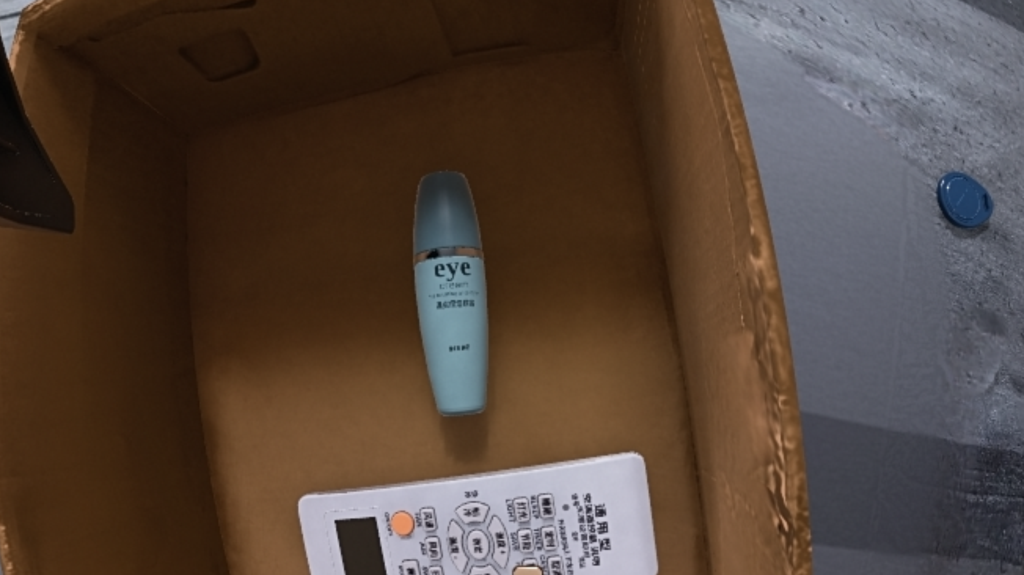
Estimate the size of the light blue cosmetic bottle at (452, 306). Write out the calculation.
Physical size ≈ 5.8 cm
Edges: (447, 248), (462, 414)
Size in the image = √((462 − 447)² + (414 − 248)²) = 167 px
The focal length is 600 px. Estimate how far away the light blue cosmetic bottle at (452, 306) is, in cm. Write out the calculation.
Distance = focal length × physical size / size in the image = 600 × 5.8 / 167 = 20.8 cm
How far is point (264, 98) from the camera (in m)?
0.223
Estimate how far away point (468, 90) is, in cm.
23.3
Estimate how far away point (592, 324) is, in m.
0.229
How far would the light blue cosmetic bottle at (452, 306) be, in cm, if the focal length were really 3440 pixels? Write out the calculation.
Distance = focal length × physical size / size in the image = 3440 × 5.8 / 167 = 119.5 cm
